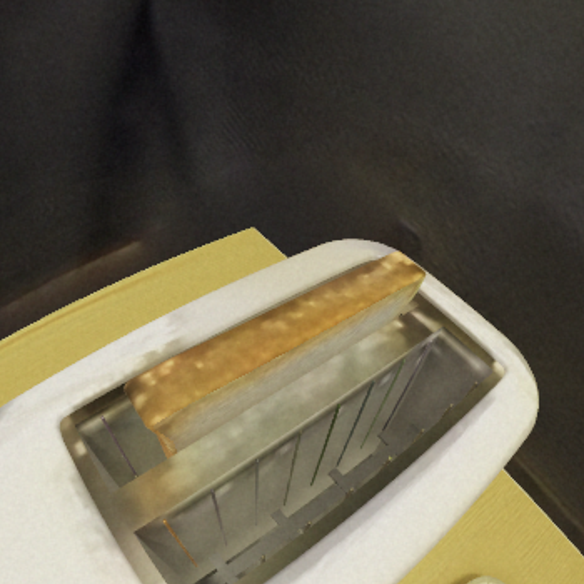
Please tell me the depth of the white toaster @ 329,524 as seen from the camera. Around 11.3 centimetres.
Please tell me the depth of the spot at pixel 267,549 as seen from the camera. Around 16.5 centimetres.
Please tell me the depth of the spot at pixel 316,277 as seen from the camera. Around 18.8 centimetres.
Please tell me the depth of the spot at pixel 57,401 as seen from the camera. Around 13.2 centimetres.
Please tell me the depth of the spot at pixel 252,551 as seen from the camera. Around 16.4 centimetres.
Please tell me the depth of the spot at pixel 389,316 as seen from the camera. Around 16.8 centimetres.
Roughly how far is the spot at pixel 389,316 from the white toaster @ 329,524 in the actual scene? roughly 8.6 centimetres
